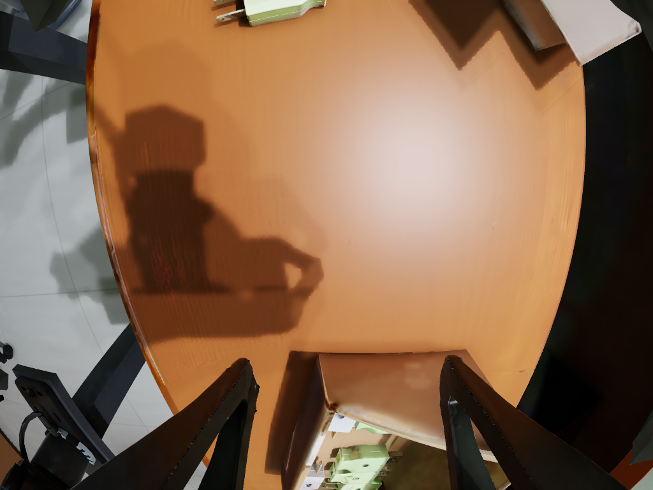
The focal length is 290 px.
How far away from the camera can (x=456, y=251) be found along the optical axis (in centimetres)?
18.4

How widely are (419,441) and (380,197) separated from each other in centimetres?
14.3

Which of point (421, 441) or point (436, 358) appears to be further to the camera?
point (436, 358)

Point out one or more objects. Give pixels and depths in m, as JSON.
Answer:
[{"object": "green spare plug", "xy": [374, 459], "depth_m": 0.208}]

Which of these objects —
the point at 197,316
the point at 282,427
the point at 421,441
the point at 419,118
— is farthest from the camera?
the point at 282,427

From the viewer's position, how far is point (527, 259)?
193 millimetres

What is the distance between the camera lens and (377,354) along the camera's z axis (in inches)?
8.01

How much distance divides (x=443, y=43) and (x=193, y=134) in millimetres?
160

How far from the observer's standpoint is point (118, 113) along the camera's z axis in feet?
0.444

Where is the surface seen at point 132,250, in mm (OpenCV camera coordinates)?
(-127, 4, 163)

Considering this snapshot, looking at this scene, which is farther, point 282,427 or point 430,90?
point 282,427

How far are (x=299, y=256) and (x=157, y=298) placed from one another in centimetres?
10.4

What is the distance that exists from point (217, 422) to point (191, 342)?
0.144 meters

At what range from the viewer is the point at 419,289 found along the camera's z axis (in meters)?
0.190

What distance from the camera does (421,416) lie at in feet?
0.473

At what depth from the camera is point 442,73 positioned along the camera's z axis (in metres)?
0.146

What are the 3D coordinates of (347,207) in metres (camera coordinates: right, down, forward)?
(0.012, -0.022, 0.168)

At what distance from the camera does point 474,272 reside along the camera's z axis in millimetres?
191
